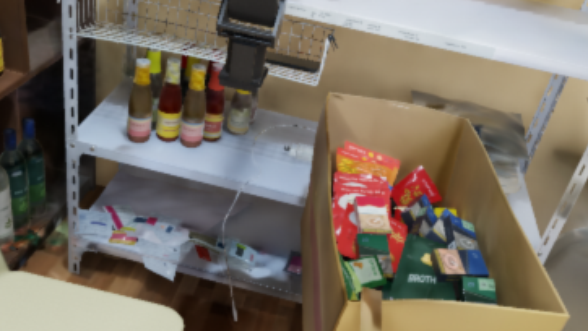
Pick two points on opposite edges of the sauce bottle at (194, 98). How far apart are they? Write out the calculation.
True size ~ 21.8 cm
Edge pixels: (189, 147), (199, 63)
Size in pixels = sqrt((199 - 189)**2 + (147 - 63)**2) = 85 px
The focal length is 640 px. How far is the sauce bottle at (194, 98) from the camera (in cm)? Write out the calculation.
Depth = focal length * true size / size in pixels = 640 * 21.8 / 85 = 164.1 cm
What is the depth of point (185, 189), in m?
1.94
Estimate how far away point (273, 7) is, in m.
0.89
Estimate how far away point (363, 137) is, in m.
1.36
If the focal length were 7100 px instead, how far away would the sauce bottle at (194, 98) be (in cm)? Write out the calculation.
Depth = focal length * true size / size in pixels = 7100 * 21.8 / 85 = 1820.9 cm
